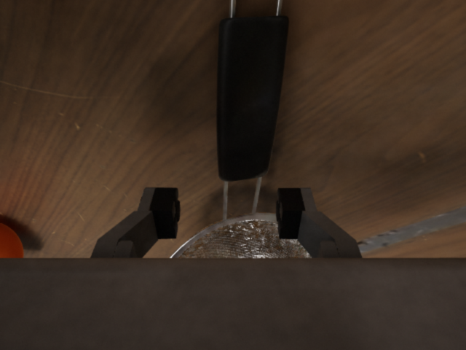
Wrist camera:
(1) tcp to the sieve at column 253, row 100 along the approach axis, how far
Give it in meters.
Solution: The sieve at column 253, row 100 is 0.030 m ahead.
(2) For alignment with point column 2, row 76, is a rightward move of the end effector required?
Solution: no
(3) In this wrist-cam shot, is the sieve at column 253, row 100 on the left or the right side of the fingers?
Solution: Easy: right.
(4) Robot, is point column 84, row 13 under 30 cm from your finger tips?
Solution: yes
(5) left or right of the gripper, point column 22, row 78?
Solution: My answer: left.
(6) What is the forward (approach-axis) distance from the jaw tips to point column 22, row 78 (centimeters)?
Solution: 7.5 cm ahead.
